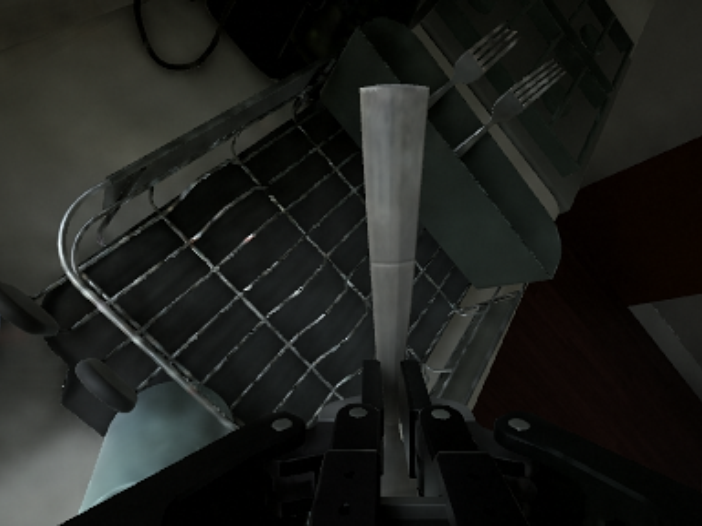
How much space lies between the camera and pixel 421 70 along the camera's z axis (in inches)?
16.71

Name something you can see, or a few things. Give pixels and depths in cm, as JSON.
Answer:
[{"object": "cutlery caddy", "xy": [476, 216], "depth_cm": 42.1}, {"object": "fork", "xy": [501, 106], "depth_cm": 41.3}, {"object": "dish rack", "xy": [128, 189], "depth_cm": 29.4}]

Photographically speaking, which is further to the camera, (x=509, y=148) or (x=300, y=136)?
(x=509, y=148)

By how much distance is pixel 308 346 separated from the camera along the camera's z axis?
404 millimetres

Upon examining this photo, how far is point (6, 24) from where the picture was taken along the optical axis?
365 mm

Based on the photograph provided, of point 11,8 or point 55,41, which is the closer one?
point 11,8

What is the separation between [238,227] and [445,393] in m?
0.261

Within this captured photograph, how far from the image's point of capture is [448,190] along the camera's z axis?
0.422m

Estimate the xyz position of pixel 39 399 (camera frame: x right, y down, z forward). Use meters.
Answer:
(-0.230, 0.101, 0.312)

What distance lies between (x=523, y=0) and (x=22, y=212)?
0.985 metres

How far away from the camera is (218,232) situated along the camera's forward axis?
1.275ft

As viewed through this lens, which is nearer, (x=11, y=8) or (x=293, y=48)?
(x=11, y=8)

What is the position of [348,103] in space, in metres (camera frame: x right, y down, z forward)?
(-0.002, -0.170, 0.431)

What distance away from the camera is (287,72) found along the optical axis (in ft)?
1.580

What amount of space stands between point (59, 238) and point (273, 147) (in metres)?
0.239

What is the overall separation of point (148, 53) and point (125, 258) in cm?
22.6

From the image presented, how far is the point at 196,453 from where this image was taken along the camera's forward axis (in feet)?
0.297

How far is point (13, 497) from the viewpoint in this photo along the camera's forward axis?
0.292 m
